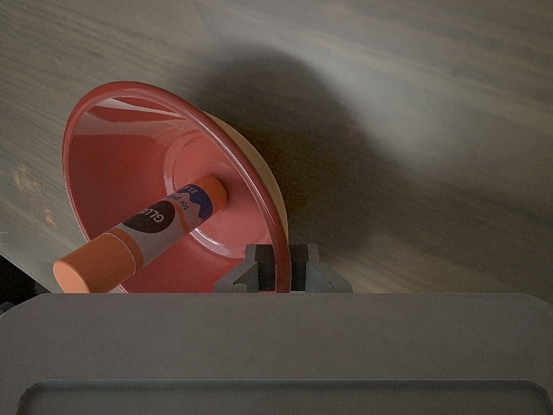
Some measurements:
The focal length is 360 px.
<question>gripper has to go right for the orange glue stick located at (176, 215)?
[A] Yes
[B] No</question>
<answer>[B] No</answer>
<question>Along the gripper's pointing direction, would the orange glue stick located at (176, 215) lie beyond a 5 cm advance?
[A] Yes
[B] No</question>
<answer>[B] No</answer>
